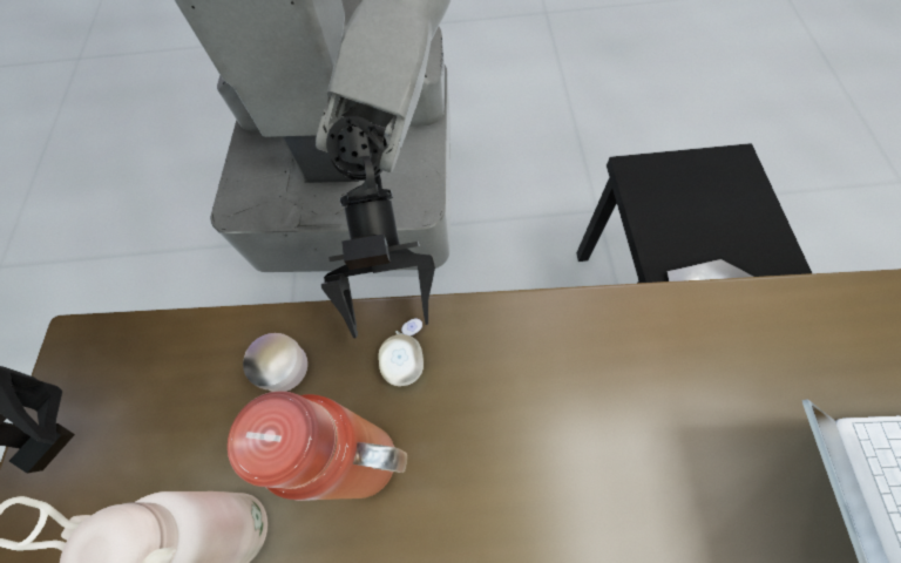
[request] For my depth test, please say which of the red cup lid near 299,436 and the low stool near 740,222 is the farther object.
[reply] low stool
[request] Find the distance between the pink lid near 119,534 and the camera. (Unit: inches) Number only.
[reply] 13.1
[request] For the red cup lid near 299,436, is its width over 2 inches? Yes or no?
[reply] yes
